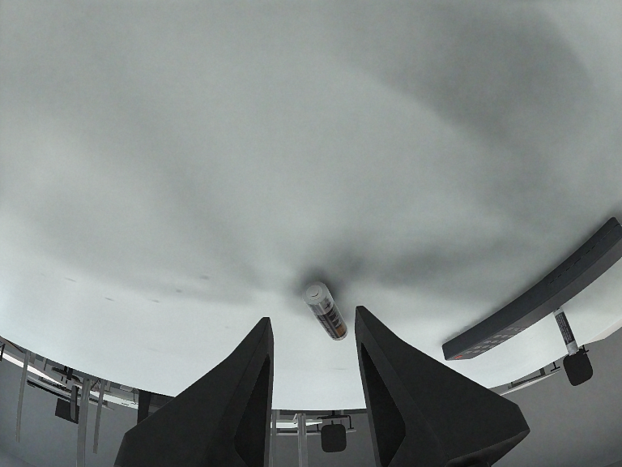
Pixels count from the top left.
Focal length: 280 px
Less than 5 cm between the lens and the point at x=532, y=242?

nope

How far is the point at x=405, y=196 from where the picture was taken? (in centimetres)

~8 cm

Distance from the battery at pixel x=318, y=298 to the point at x=405, y=196? (in centimetres)

~5 cm

The dark grey remote control at pixel x=535, y=298 or the battery at pixel x=318, y=298: which one is farther away from the camera?

the dark grey remote control

Any idea how far the dark grey remote control at pixel x=535, y=298 is from the point at x=254, y=313? (in centimetres)

~16 cm

From the camera, how far is the point at x=466, y=216? (in centimetres)

~9 cm

What's the z-distance of the point at x=465, y=175 from the camera? (in centimetres)

~7 cm

